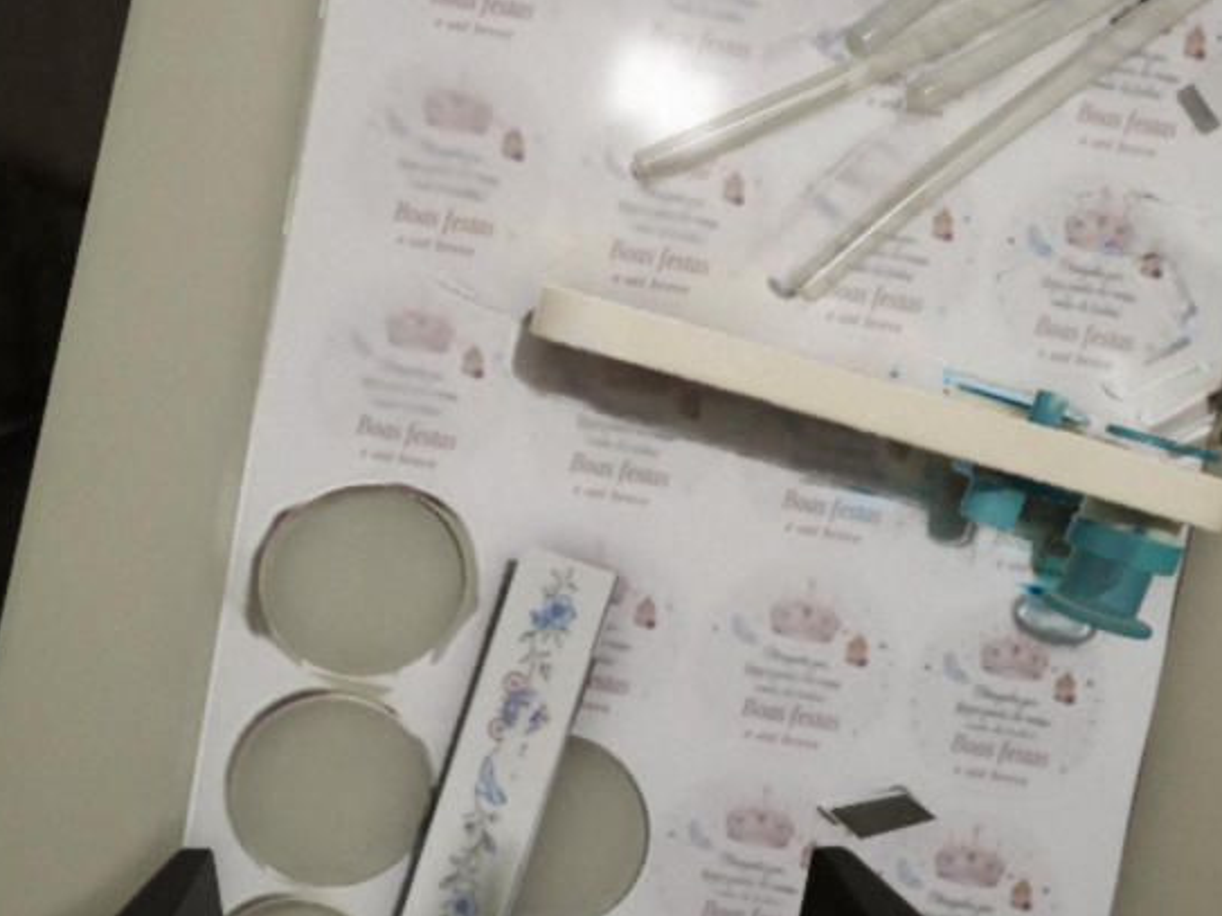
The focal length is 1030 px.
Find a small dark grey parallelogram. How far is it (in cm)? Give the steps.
Position in the image: (867, 811)
Endpoints: (844, 824), (922, 807)
Size in pixels = sqrt((922 - 844)**2 + (824 - 807)**2) = 80 px
Real size ~ 1.8 cm
Distance = focal length * real size / size in pixels = 1030 * 1.8 / 80 = 23.2 cm
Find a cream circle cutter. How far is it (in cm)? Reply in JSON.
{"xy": [1108, 566], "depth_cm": 21.1}
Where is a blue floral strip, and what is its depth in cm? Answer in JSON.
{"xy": [487, 806], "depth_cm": 22.1}
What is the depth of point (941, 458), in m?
0.228
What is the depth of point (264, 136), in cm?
22.9
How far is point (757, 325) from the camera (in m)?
0.226
